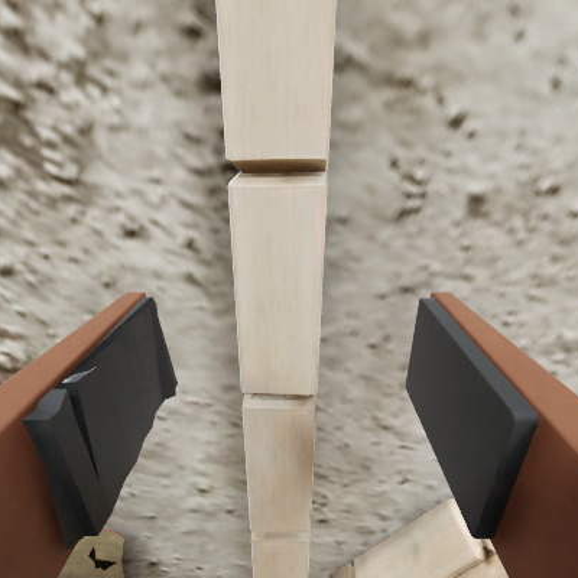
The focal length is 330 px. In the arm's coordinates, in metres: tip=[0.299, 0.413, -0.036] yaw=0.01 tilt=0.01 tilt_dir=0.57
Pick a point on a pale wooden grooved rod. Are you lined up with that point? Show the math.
Pale wooden grooved rod: pixel (268, 204)
Where the gripper would land: (290, 308)
Offset right in the image ≈ -0.006 m
Offset up in the image ≈ 0.030 m
Image right, in the arm's axes = (cos(yaw), sin(yaw)) = (cos(0.01), sin(0.01)) = (1.000, 0.010)
Image up, in the arm's axes = (-sin(yaw), cos(yaw)) = (-0.010, 1.000)
Move = offset right × image right + offset up × image up = -0.006 × (1.000, 0.010) + 0.030 × (-0.010, 1.000) = (-0.006, 0.030) m
New position = tip + move = (0.299, 0.413) + (-0.006, 0.030) = (0.293, 0.443) m
Length of the move = √((-0.006)² + 0.030²) = 0.031 m
Lined up (within 0.02 m)? 0.031 ≥ 0.02, so no
